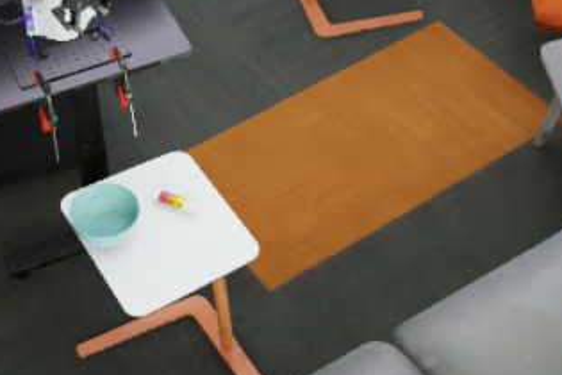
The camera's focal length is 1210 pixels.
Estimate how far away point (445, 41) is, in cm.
429.1
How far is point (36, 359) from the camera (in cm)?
339.1
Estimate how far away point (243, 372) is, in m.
3.308
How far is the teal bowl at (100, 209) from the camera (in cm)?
291.4
